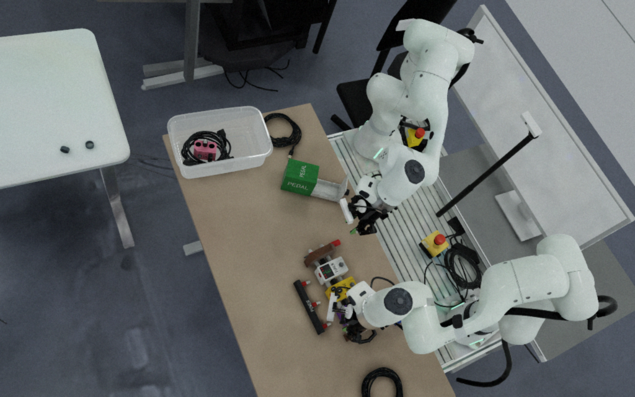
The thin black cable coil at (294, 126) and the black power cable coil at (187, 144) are 0.42 meters apart.
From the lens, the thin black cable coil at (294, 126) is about 1.95 meters away.
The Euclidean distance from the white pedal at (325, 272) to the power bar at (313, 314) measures 0.14 meters.
